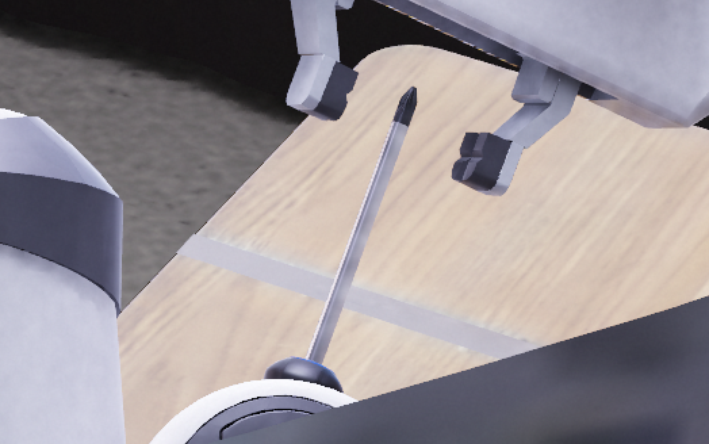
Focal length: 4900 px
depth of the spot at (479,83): 2.34 m
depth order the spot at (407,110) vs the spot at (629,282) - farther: the spot at (629,282)
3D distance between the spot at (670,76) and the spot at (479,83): 0.67 m
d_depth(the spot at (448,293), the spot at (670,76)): 0.51 m
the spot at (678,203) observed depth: 2.26 m
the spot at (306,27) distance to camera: 1.63 m
